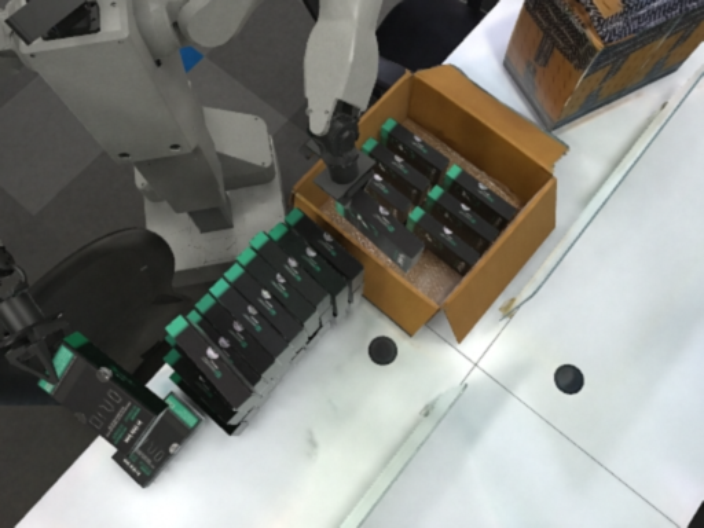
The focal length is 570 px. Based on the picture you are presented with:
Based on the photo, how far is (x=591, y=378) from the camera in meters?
1.43

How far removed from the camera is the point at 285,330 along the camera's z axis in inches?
44.83

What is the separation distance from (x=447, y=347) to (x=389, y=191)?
42.2cm

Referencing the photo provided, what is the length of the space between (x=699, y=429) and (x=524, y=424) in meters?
0.43

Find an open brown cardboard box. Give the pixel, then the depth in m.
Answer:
[436,99], 1.469 m

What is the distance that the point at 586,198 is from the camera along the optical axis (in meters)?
1.57

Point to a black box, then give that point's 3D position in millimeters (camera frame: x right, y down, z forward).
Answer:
(120, 410), at (-378, 239, 930)

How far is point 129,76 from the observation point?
107.2 centimetres

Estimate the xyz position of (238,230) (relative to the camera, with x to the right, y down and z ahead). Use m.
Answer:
(-0.410, -0.122, 2.060)

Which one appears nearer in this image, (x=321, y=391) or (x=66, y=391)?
(x=66, y=391)

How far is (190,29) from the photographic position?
3.613 feet

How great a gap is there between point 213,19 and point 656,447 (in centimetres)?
138.6

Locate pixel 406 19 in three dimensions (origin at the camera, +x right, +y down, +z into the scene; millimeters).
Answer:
(184, -829, 1934)

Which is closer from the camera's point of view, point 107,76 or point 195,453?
point 107,76

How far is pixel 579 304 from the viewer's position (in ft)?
4.87

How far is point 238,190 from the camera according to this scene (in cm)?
210.1

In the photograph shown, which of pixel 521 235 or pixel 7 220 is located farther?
pixel 7 220

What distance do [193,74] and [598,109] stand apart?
67.46 inches

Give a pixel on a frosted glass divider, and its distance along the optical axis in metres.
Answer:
(505,310), 1.446 metres

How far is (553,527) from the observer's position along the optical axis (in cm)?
132.8
